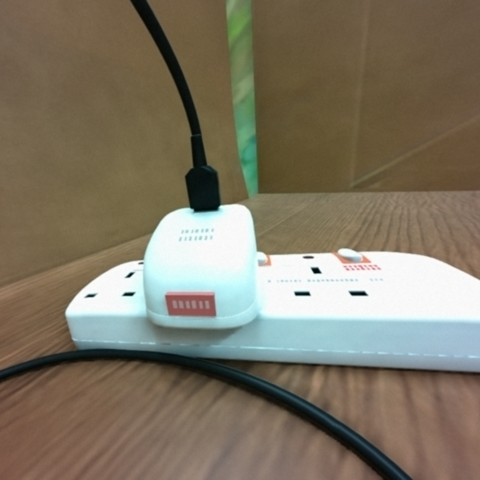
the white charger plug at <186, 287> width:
45 mm
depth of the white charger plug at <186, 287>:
83 mm
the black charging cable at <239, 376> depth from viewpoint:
89 mm
